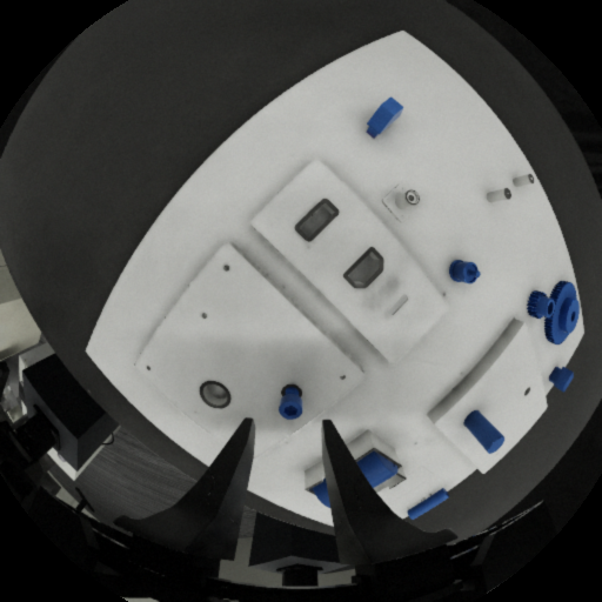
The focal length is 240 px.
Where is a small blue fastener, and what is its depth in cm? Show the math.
Pixel: (295, 409)
Edge pixels: (279, 403), (303, 403)
Apparent size = 303 − 279 = 24 px
Physical size ≈ 1.2 cm
Distance from the camera = focal length × physical size / apparent size = 240 × 1.2 / 24 = 12.0 cm
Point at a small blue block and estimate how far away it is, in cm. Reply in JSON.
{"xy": [386, 112], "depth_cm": 9.0}
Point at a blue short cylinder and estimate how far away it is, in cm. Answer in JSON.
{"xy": [469, 273], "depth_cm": 11.6}
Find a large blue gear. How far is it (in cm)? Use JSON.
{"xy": [562, 315], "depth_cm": 12.3}
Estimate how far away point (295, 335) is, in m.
0.13
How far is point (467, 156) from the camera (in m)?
0.12
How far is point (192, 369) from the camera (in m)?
0.13
